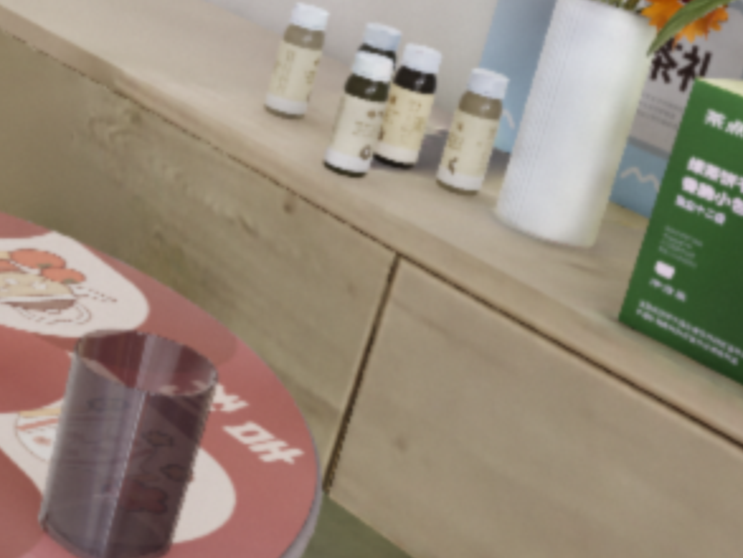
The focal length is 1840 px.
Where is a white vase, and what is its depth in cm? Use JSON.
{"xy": [579, 44], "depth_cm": 146.7}
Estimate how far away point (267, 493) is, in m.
0.954
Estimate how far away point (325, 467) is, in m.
1.511
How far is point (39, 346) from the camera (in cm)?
106.7
